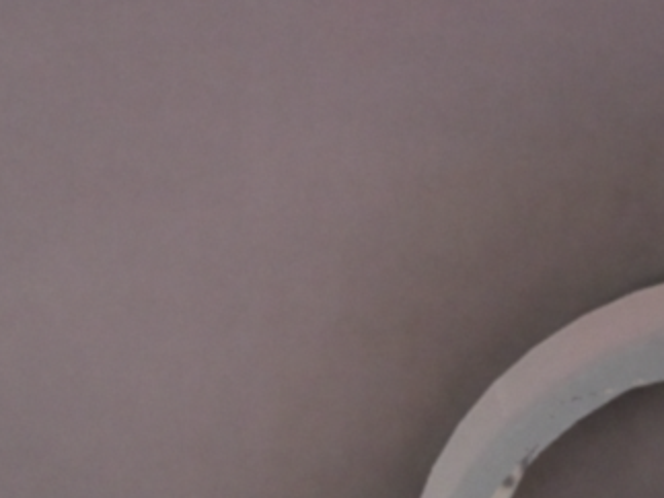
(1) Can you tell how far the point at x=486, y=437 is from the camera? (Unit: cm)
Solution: 8.8
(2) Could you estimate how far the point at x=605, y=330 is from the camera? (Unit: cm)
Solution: 8.8
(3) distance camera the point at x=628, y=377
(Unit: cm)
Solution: 8.5
